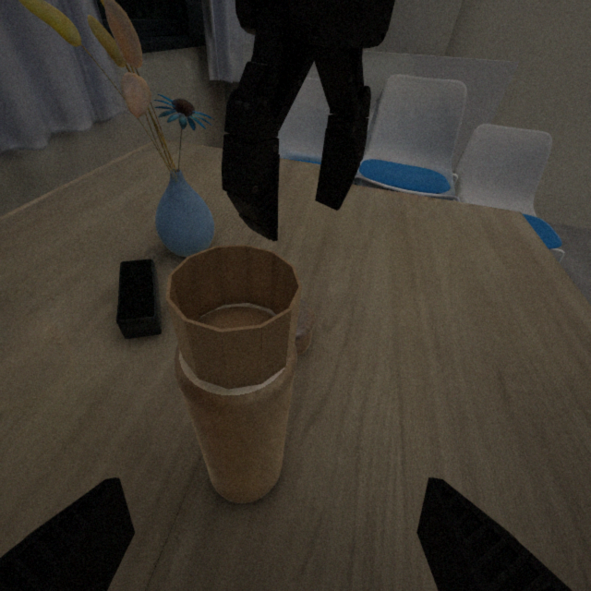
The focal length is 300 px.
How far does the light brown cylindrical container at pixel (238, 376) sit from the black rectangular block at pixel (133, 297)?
28.9cm
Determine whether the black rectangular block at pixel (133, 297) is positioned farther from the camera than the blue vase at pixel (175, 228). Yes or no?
no
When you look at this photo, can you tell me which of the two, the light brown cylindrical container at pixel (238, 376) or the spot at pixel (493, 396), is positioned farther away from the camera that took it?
the spot at pixel (493, 396)
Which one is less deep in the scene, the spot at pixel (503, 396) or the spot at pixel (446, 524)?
the spot at pixel (446, 524)
